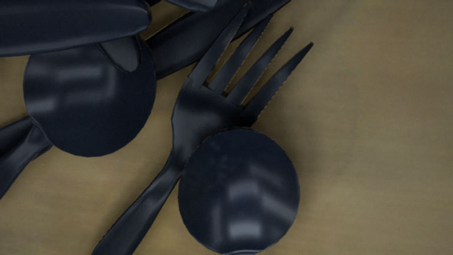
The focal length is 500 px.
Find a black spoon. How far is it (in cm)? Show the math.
Location: (244, 170)
Edges: (178, 190), (299, 190)
Size in pixels = 299 - 178 = 121 px
Physical size ~ 3.7 cm
Distance from the camera = focal length * physical size / size in pixels = 500 * 3.7 / 121 = 15.3 cm
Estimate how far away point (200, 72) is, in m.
0.138
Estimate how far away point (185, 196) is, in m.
0.150
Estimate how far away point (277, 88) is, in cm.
13.4
